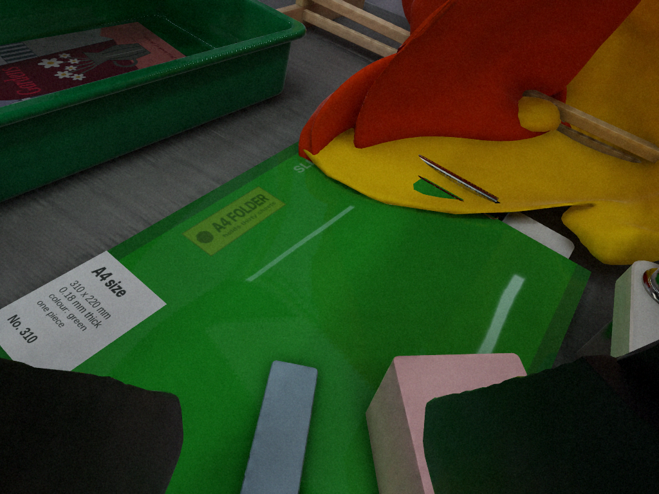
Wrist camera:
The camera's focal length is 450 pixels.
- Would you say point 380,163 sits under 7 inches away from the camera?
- No.
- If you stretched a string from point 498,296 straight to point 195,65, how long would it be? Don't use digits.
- Eleven inches.
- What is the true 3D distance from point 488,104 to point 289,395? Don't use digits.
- Twelve inches.
